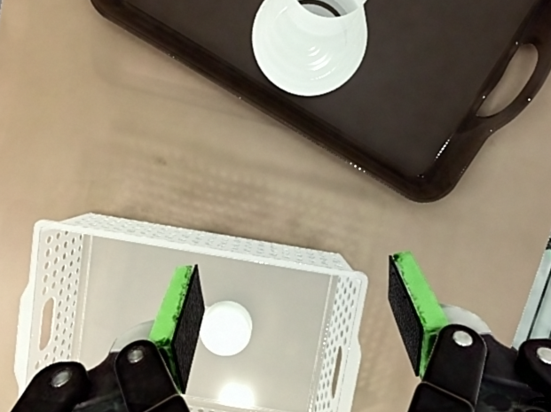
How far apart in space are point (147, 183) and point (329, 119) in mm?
198

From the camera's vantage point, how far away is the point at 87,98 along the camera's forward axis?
36.9cm

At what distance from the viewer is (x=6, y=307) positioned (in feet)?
1.376

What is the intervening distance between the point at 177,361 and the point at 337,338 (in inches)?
11.24

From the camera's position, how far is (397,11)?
1.118ft

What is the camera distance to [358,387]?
43.5 cm

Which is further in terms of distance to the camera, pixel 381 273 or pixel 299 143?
pixel 381 273

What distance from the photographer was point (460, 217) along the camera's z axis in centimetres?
39.1

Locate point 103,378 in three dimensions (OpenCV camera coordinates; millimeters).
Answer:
(-48, 47, 110)

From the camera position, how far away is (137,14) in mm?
344

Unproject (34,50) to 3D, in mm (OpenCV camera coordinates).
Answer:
(-242, -158, 359)

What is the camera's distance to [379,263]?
1.323ft

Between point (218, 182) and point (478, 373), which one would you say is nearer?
point (478, 373)

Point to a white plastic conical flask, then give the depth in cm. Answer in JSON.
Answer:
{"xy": [326, 46], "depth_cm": 24.4}

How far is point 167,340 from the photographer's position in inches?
4.58

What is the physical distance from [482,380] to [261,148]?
30.2 centimetres

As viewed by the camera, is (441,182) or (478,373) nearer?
(478,373)

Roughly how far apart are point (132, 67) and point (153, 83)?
0.026m
